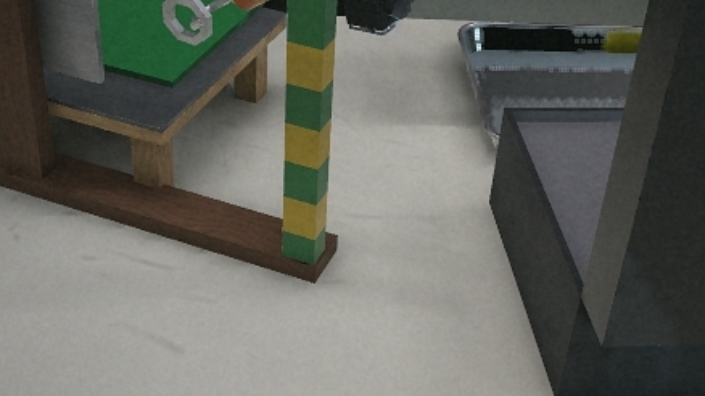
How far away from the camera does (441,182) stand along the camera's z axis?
682 mm

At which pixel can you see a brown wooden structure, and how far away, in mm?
[7, 12], 575 mm

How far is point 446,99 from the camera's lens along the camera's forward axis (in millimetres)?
769

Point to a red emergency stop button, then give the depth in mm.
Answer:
[364, 2], 682 mm

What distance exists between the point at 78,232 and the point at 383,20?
0.788 ft

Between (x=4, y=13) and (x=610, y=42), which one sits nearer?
(x=4, y=13)

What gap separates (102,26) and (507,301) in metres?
0.322

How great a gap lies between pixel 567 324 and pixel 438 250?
0.431 ft

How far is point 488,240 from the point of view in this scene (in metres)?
0.635

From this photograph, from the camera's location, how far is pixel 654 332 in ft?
1.504

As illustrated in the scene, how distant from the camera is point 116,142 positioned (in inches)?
27.53

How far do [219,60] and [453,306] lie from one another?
0.731 ft

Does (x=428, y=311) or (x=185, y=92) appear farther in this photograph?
(x=185, y=92)

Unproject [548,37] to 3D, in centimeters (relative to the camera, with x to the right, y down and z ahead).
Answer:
(16.0, -13.1, 83.3)

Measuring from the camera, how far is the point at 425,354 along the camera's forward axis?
554mm

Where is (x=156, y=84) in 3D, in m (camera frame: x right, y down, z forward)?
(-0.121, -0.070, 0.638)

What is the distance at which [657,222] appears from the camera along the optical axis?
1.382 ft

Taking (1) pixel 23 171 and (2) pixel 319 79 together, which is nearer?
(2) pixel 319 79

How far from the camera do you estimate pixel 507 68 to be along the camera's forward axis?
0.811 m
